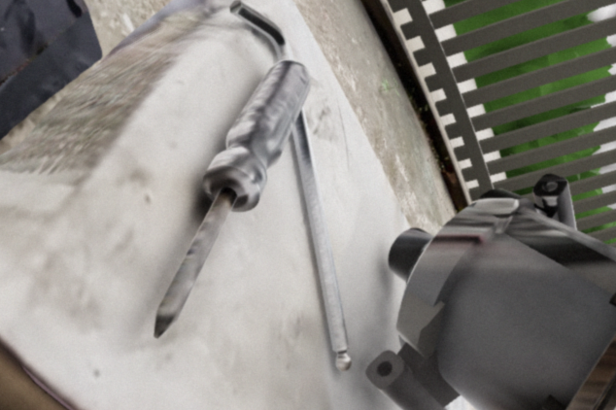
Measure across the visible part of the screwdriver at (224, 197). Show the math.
Physical span ~ 2.0 cm
Opposite edges: (203, 187), (249, 210)
Span in the image = sqrt((249 - 203)**2 + (210 - 187)**2) = 51 px
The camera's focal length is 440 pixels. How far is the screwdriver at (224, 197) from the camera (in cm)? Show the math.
Distance = focal length * physical span / span in the image = 440 * 2.0 / 51 = 17.3 cm
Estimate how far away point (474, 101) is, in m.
1.670
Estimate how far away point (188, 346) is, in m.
0.149
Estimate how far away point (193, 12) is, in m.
0.248
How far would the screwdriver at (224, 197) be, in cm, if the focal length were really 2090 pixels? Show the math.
Distance = focal length * physical span / span in the image = 2090 * 2.0 / 51 = 82.0 cm
